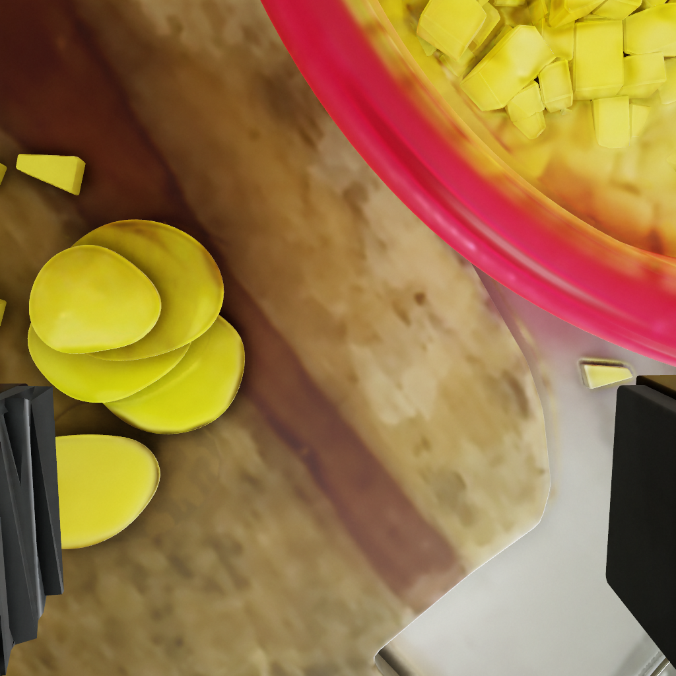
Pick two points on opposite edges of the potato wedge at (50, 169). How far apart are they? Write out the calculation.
Real span ≈ 1.0 cm
Opposite edges: (45, 182), (56, 155)
Apparent span = sqrt((56 - 45)^2 + (182 - 155)^2) = 29 px
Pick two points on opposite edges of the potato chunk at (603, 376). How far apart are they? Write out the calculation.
Real span ≈ 2.0 cm
Opposite edges: (582, 375), (625, 379)
Apparent span = sqrt((625 - 582)^2 + (379 - 375)^2) = 43 px
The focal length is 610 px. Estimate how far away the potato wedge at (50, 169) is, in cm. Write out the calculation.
Depth = focal length * real span / apparent span = 610 * 1.0 / 29 = 21.0 cm
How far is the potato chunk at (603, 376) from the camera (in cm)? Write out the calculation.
Depth = focal length * real span / apparent span = 610 * 2.0 / 43 = 28.4 cm
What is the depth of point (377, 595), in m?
0.256
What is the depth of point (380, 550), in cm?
25.5
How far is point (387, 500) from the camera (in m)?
0.254
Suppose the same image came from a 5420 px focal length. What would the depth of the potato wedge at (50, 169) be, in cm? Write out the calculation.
Depth = focal length * real span / apparent span = 5420 * 1.0 / 29 = 186.9 cm
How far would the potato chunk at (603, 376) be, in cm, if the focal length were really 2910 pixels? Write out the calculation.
Depth = focal length * real span / apparent span = 2910 * 2.0 / 43 = 135.3 cm
